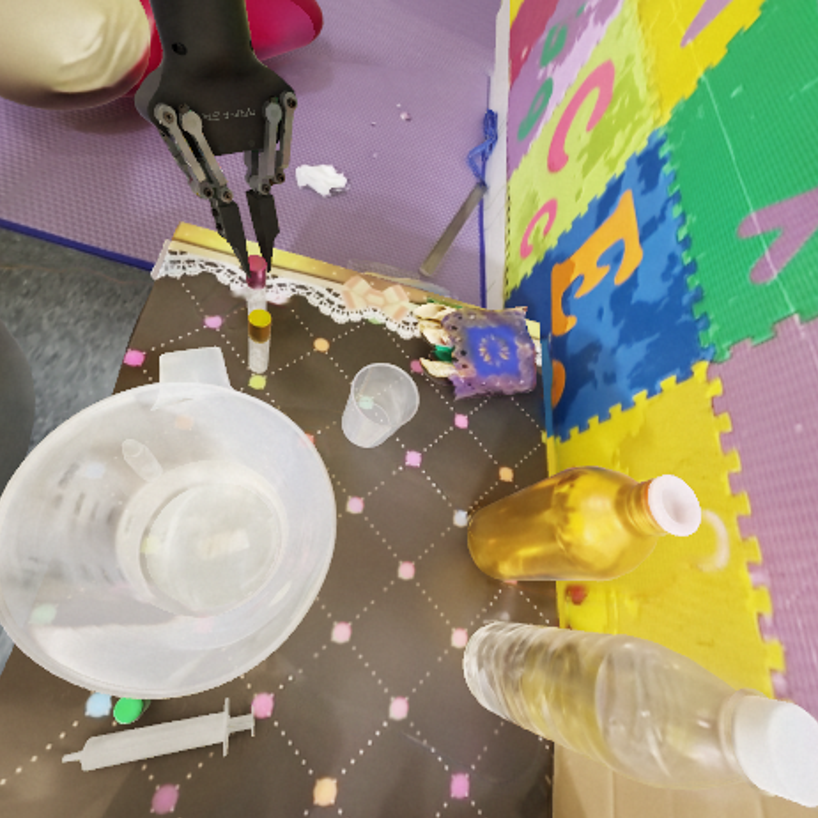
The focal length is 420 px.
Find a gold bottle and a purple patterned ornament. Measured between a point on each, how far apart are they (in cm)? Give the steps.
Gold bottle: pixel (597, 542), depth ≈ 25.3 cm
Purple patterned ornament: pixel (484, 349), depth ≈ 44.2 cm
Gap across the image ≈ 15.3 cm
Depth gap = 44.2 - 25.3 = 18.9 cm
Total distance = √(gap across the image² + depth gap²) = √(15.3² + 18.9²) = 24.3 cm
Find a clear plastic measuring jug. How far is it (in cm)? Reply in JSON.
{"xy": [87, 533], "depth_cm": 22.8}
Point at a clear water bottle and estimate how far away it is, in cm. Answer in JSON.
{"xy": [558, 675], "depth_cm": 24.1}
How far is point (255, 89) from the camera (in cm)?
25.8
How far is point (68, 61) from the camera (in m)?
0.606
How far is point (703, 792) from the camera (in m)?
0.257
